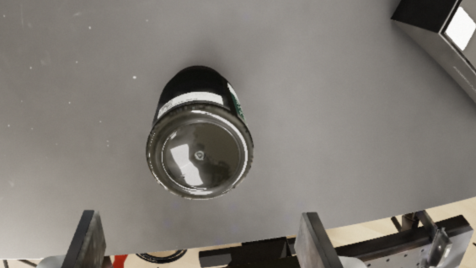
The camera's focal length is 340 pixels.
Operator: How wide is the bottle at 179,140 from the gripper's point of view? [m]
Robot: 0.060
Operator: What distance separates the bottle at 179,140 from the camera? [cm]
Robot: 18.9
